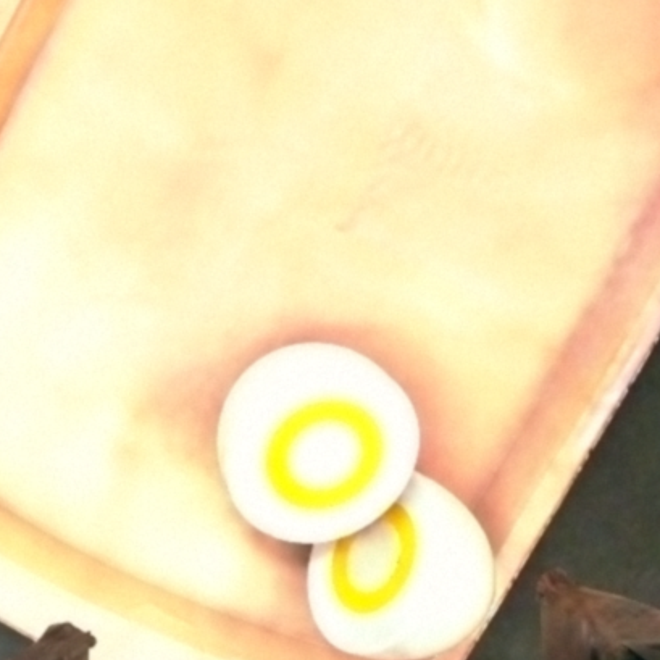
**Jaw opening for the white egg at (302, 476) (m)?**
The white egg at (302, 476): about 0.039 metres.

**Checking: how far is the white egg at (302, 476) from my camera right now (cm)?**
It's about 19.4 centimetres away.

